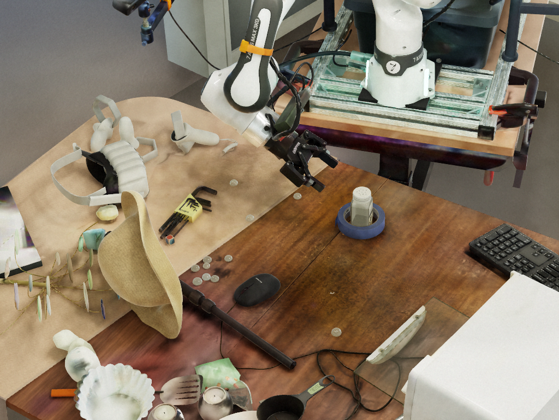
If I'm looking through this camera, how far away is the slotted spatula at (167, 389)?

About 2.34 m from the camera.

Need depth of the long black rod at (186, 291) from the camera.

The camera is 2.51 m from the long black rod at (186, 291).

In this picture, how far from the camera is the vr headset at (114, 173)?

Its depth is about 2.75 m.

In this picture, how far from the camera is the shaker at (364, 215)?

Estimated at 2.66 m.

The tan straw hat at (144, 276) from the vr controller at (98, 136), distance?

Around 0.66 m, point to point.

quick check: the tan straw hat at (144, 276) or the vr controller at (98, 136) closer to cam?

The closer one is the tan straw hat.

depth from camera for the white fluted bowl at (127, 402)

Maybe 2.32 m.

